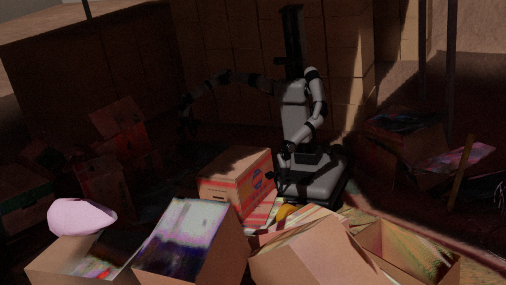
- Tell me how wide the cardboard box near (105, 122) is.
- Around 0.21 meters, I'd say.
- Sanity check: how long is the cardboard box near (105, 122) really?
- It's about 0.37 meters long.
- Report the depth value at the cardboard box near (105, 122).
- It's 3.42 meters away.
